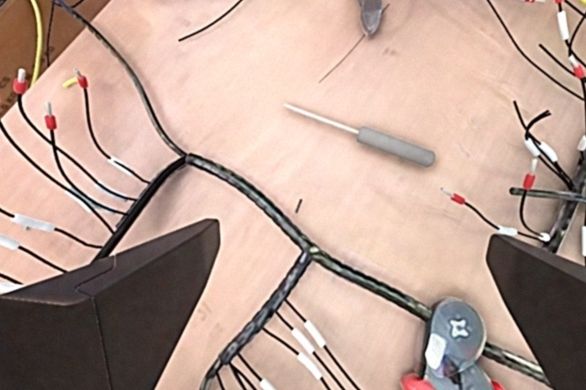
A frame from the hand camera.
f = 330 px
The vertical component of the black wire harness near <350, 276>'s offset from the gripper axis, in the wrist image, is 0.110 m down.
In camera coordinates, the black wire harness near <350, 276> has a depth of 0.267 m.
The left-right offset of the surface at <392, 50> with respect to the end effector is 0.059 m to the right.
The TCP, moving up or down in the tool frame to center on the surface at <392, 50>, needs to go 0.070 m up.
